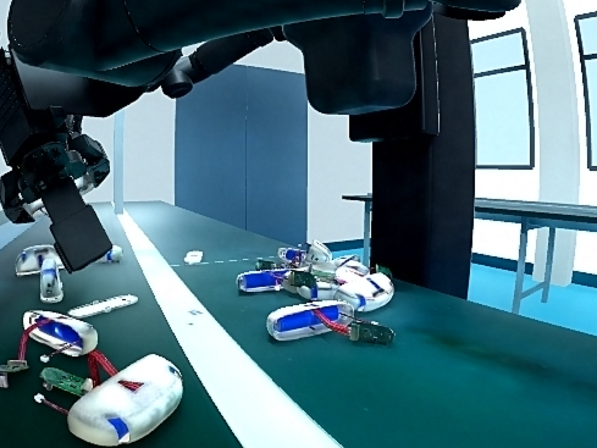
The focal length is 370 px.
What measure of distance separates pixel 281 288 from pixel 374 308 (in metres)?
0.144

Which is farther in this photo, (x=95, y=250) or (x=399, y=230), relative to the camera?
(x=399, y=230)

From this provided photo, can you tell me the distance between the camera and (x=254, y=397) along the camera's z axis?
0.254 meters

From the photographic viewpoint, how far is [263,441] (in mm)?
204

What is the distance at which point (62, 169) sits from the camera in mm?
256

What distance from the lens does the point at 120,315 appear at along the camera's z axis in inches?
15.41

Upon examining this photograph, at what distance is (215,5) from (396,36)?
432 millimetres

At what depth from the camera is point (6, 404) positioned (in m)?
0.189

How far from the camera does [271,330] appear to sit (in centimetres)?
34.9

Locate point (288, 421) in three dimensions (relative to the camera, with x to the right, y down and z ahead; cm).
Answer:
(-0.6, 13.1, 22.5)

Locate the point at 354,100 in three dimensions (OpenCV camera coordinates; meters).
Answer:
(0.084, -0.184, 0.535)

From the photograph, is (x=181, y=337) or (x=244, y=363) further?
(x=181, y=337)

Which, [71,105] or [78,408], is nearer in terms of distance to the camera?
[78,408]

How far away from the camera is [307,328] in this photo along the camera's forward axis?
0.385 meters

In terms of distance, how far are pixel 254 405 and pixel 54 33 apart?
266mm

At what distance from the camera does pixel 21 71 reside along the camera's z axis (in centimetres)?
19.5

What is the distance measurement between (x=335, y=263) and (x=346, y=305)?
18.3cm
